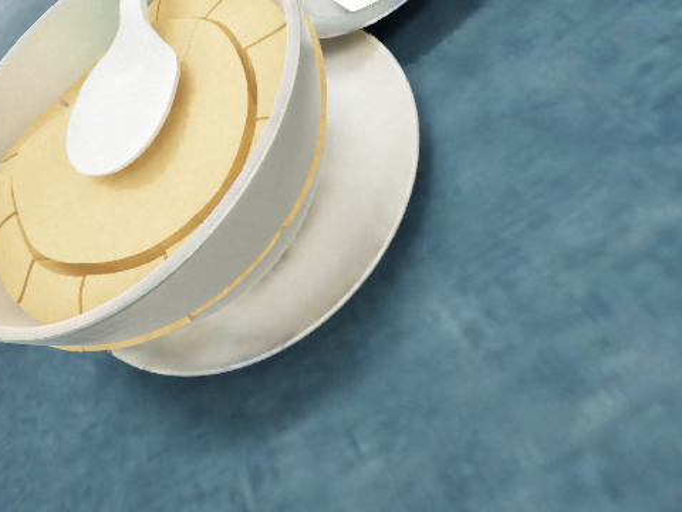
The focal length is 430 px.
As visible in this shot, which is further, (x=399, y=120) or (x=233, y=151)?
(x=399, y=120)

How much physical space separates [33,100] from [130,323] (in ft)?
0.347

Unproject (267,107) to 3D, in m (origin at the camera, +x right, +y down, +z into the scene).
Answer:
(-0.018, -0.037, 0.106)

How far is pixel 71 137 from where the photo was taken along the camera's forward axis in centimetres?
11.6

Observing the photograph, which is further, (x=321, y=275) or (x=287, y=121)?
(x=321, y=275)

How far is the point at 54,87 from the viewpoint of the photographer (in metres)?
0.144

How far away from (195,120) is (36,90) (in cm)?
7.4

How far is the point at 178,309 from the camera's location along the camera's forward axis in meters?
0.090

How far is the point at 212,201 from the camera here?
0.103 m

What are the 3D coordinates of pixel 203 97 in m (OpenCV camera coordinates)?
(-0.036, -0.041, 0.111)

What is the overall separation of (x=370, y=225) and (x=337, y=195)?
0.018 metres

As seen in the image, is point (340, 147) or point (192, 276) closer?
point (192, 276)

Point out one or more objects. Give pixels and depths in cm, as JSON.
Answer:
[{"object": "white spoon", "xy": [114, 93], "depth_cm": 12.2}]

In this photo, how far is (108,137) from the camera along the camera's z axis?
0.116 metres

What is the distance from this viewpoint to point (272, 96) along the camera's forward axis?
0.351 feet

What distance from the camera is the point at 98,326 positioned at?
0.082m

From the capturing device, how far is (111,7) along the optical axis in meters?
0.137

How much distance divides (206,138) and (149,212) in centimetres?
2.3
